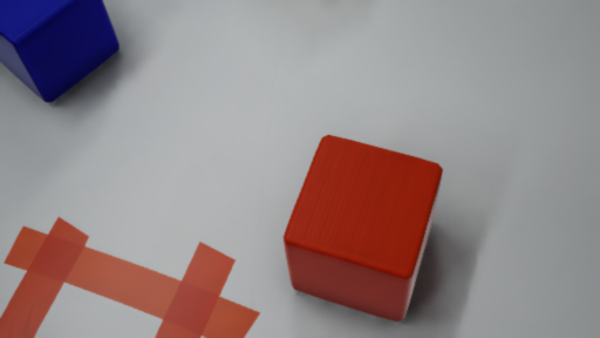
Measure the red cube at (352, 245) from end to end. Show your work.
True size ≈ 6.7 cm
Edges: (336, 303), (381, 147)
Size in pixels = √((381 − 336)² + (303 − 147)²) = 162 px
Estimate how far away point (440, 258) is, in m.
0.321
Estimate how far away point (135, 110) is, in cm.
36.7
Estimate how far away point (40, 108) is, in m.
0.370
